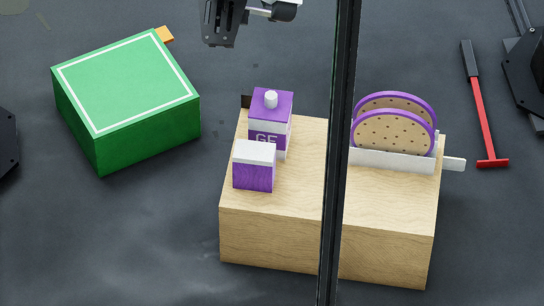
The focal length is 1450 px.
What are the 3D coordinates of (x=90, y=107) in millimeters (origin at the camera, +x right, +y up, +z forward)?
(-254, 64, 2031)

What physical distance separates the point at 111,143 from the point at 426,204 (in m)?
0.45

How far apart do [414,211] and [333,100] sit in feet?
1.57

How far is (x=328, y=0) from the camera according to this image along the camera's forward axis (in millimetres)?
2289

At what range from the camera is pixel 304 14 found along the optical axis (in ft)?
7.45

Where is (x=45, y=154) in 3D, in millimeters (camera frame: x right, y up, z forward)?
(-327, -2, 2093)

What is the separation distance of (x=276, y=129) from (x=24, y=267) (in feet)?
1.31

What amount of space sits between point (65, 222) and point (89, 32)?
1.179ft

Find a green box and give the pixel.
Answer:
[117,123]

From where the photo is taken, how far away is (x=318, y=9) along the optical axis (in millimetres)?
2277

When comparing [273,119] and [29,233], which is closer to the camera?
[273,119]

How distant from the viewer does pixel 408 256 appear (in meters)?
1.90

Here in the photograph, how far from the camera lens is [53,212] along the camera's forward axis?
2.03m

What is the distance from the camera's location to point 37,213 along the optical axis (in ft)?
6.65

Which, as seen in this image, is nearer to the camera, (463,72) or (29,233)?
(29,233)

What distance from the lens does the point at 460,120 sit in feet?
7.02

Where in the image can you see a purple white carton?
(261, 109)

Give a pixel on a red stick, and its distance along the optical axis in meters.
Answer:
(464, 49), 2.206 meters

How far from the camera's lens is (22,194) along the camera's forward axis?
80.59 inches

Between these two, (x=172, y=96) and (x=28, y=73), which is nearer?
(x=172, y=96)

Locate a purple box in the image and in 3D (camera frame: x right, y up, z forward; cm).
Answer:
[262, 162], at (-1.3, -1.2, 184.7)
